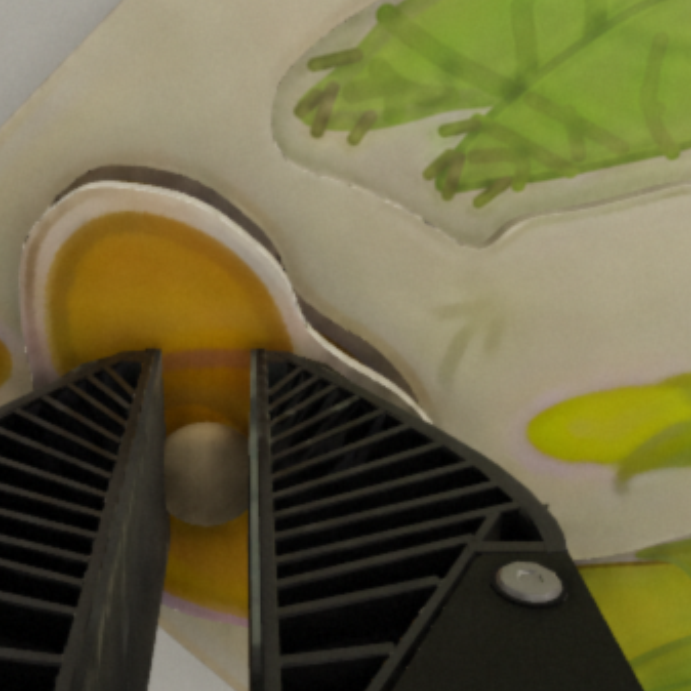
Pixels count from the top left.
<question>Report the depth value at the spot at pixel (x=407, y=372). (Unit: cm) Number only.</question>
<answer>14.1</answer>
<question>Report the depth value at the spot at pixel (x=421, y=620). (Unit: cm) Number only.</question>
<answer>6.7</answer>
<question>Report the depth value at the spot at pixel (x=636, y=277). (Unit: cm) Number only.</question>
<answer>13.9</answer>
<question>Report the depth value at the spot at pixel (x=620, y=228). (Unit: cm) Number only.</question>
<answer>13.6</answer>
